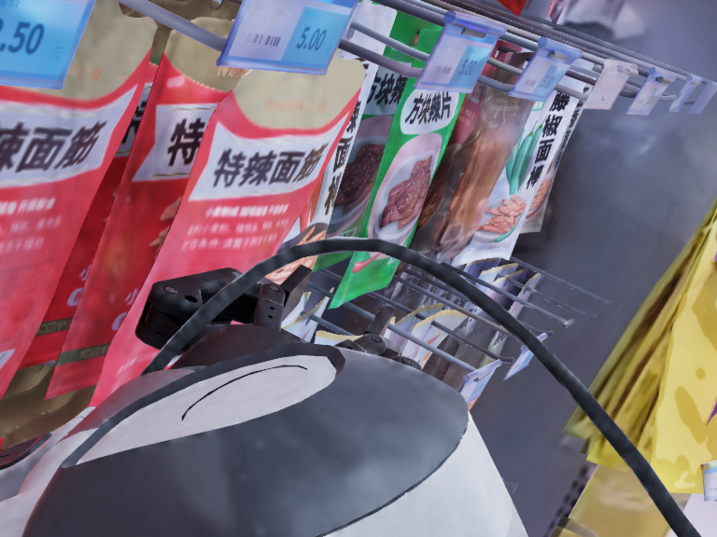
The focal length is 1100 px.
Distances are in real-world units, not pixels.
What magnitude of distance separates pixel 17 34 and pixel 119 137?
26.9 centimetres

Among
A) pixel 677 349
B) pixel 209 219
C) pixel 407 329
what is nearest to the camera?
pixel 209 219

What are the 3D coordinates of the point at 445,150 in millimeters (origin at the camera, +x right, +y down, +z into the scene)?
(85, -116, 1081)

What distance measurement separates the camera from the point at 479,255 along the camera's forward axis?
1.334 meters

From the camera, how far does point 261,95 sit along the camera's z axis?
60.4 centimetres

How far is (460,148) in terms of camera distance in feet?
3.545

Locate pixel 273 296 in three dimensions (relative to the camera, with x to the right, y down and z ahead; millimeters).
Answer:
(-40, 13, 513)

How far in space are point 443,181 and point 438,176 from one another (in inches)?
0.92

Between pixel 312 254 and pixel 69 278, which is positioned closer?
pixel 312 254

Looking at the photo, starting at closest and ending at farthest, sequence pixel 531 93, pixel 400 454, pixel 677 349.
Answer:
pixel 400 454 < pixel 531 93 < pixel 677 349

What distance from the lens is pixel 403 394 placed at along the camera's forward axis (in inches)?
9.88

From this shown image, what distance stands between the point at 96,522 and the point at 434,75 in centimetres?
38.3

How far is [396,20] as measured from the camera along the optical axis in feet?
3.026

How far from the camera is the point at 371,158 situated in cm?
99.8

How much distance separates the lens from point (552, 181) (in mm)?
1525

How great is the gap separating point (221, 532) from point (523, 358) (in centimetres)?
97.2

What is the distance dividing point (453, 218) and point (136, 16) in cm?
58.2

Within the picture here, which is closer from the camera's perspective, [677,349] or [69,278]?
[69,278]

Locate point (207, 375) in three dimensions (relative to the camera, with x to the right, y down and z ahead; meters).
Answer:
(-0.040, 0.028, 0.289)

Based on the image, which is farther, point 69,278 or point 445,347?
point 445,347

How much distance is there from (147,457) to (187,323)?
175 mm

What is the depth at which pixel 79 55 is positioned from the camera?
0.493 metres

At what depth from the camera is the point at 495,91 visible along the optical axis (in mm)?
1075
